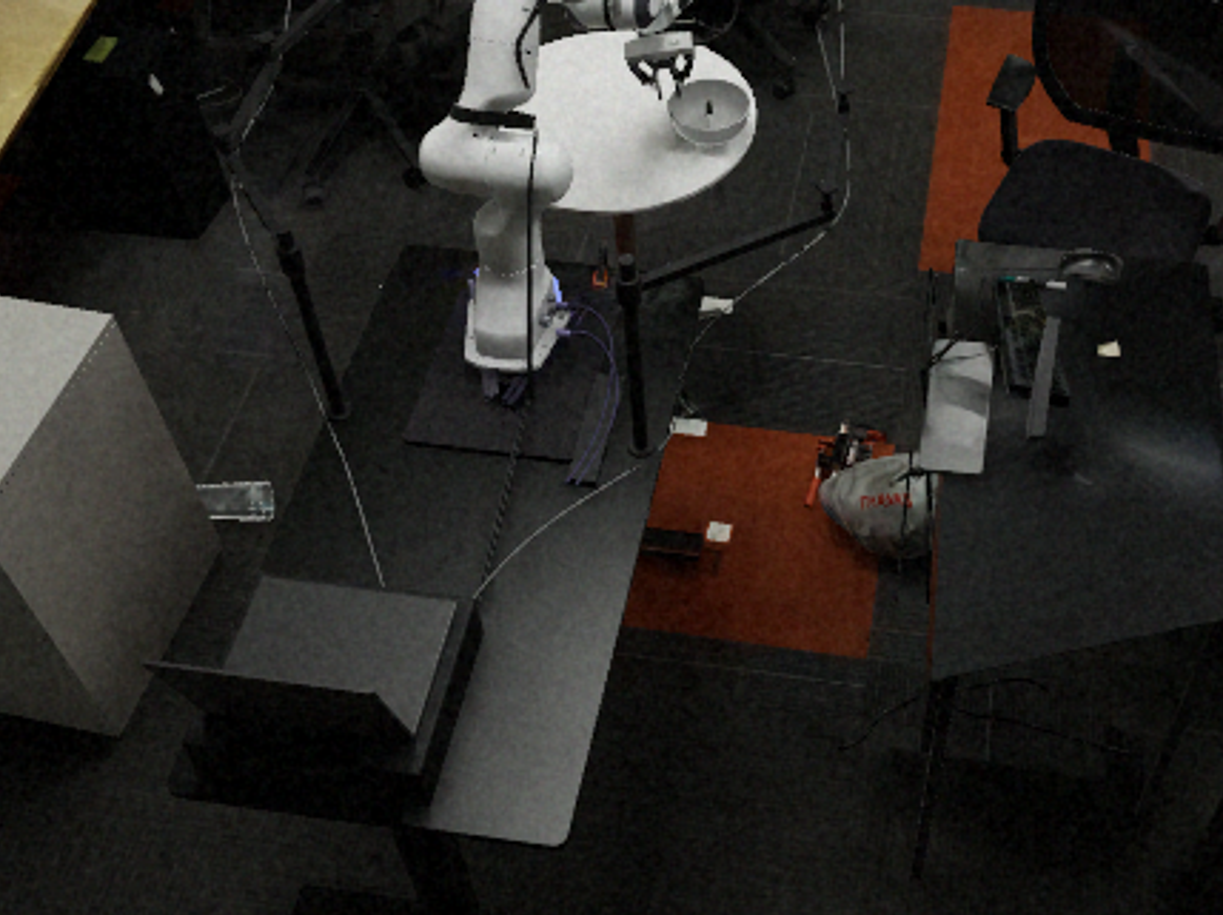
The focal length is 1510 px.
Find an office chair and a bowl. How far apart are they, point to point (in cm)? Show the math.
Office chair: at (1073, 206), depth ~ 341.5 cm
Bowl: at (734, 109), depth ~ 317.1 cm
Gap across the image ~ 78.0 cm
Depth gap = 341.5 - 317.1 = 24.4 cm
Straight-line distance = sqrt(gap across the image**2 + depth gap**2) = sqrt(78.0**2 + 24.4**2) = 81.7 cm
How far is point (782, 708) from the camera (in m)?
3.145
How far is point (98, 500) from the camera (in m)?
2.874
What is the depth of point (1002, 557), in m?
2.457
